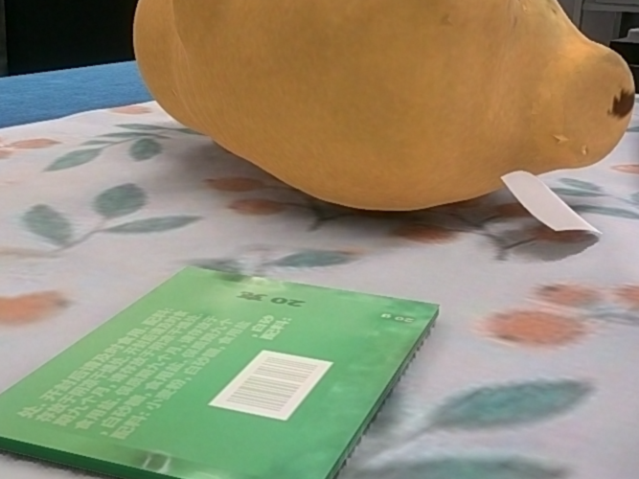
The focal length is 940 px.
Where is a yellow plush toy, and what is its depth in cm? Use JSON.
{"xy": [473, 45], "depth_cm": 25.9}
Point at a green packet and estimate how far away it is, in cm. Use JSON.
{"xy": [197, 375], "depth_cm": 19.2}
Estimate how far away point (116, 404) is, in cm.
18.0
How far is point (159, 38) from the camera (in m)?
0.36
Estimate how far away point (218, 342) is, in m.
0.21
